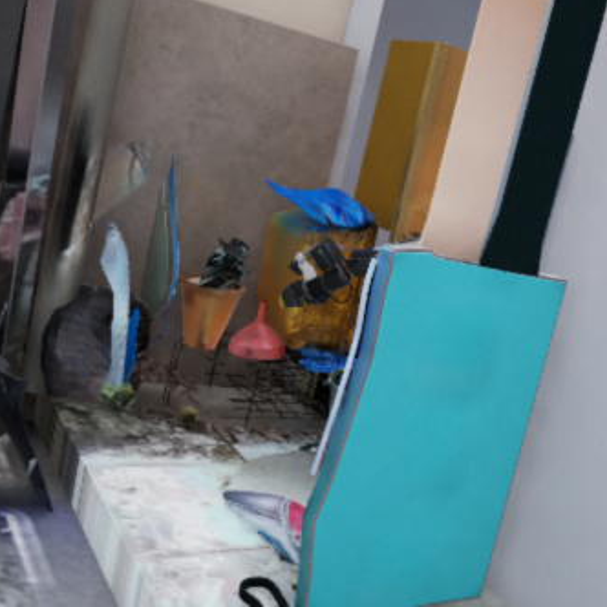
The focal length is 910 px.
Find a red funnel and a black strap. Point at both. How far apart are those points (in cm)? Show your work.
Red funnel: at (256, 333), depth ~ 244.7 cm
Black strap: at (266, 582), depth ~ 168.9 cm
Gap in the image plane ~ 43.0 cm
Depth gap = 244.7 - 168.9 = 75.8 cm
Distance = sqrt(gap in the image plane**2 + depth gap**2) = sqrt(43.0**2 + 75.8**2) = 87.1 cm
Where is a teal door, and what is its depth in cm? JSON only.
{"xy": [432, 394], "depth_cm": 162.8}
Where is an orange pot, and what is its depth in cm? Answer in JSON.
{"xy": [214, 308], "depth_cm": 244.2}
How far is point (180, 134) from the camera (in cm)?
254.0
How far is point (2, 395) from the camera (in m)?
1.856
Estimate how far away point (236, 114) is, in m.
2.608
